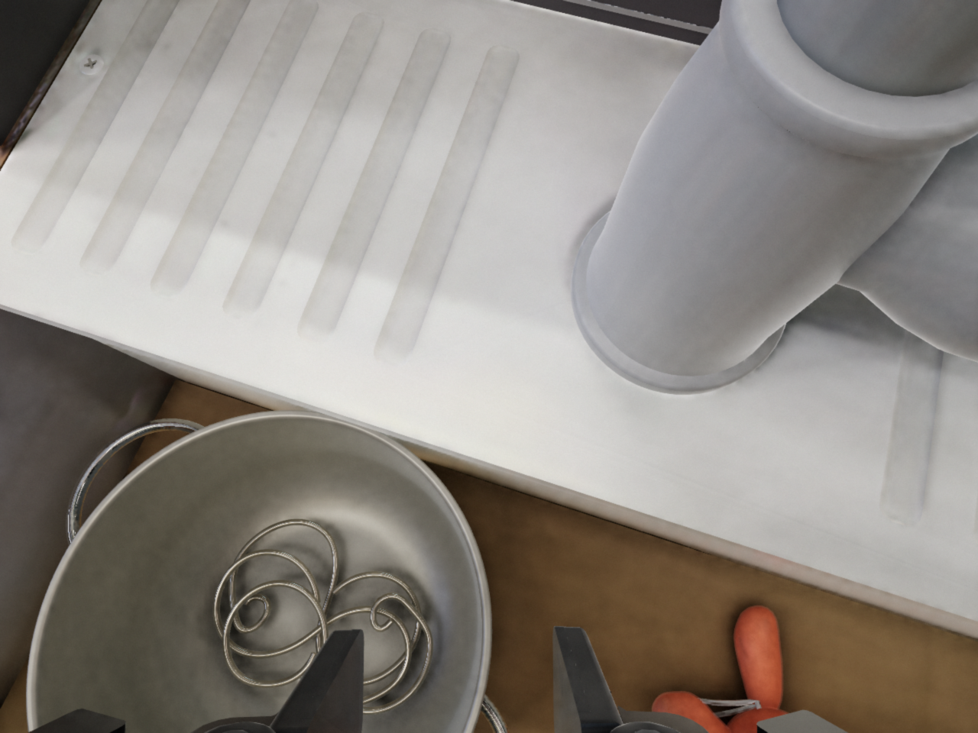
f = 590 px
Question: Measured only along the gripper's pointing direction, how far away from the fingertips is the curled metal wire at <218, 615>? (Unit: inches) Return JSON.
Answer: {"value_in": 3.4}

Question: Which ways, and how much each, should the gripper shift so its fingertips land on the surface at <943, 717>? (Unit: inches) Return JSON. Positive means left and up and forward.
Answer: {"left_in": -6.0, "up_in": -1.9, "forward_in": 3.0}

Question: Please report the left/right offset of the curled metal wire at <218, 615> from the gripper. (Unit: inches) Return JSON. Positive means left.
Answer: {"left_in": 3.4}

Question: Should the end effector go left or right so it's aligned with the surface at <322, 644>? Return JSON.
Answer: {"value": "left"}

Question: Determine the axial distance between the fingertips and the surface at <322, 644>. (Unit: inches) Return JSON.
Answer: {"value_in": 3.4}

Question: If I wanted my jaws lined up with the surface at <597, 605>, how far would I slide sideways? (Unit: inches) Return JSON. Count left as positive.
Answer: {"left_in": -1.8}

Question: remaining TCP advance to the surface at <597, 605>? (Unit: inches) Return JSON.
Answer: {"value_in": 3.6}

